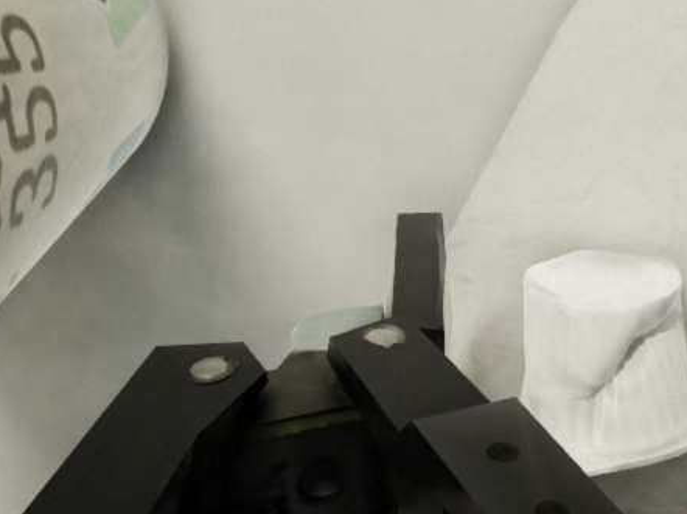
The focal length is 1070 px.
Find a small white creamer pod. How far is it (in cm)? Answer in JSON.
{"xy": [631, 410], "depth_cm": 16.4}
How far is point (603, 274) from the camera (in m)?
0.177
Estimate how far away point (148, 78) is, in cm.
17.0
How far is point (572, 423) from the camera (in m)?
0.164
